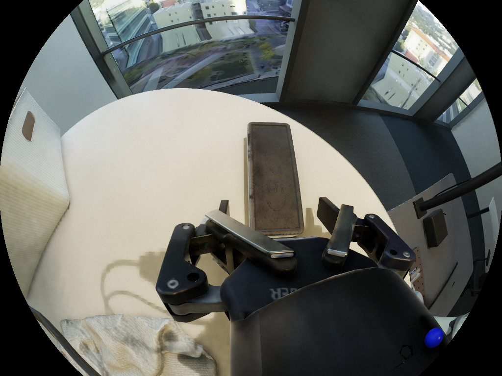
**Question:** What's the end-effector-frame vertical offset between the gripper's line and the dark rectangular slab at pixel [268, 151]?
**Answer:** up: 49 mm

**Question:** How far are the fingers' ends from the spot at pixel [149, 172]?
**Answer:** 156 mm

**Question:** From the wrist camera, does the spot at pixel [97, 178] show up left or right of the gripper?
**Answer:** left

